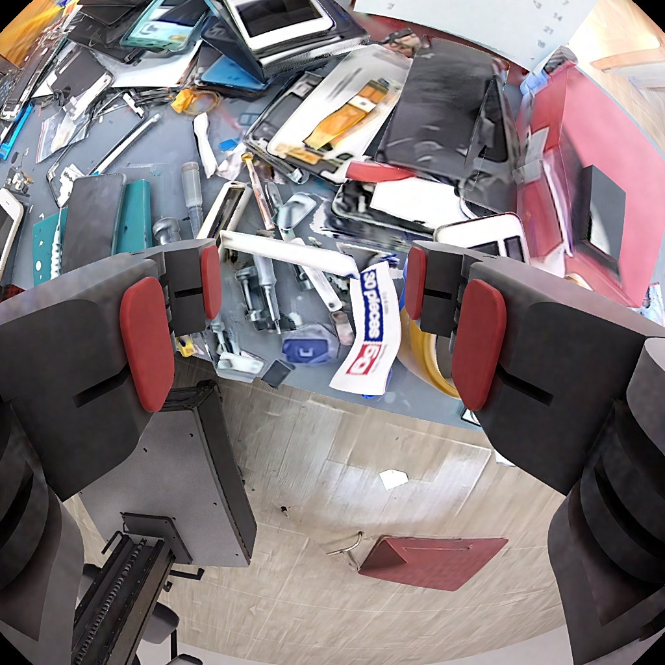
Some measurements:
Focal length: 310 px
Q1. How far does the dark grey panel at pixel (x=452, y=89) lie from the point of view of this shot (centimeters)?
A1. 20.3

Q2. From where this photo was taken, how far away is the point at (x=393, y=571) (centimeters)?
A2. 115.9

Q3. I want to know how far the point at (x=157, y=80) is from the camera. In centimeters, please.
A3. 20.7

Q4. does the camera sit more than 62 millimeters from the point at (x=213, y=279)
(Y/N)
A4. Y.

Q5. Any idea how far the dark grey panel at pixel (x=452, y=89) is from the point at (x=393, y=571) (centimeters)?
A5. 168.7

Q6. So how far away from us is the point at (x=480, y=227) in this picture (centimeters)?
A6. 20.2

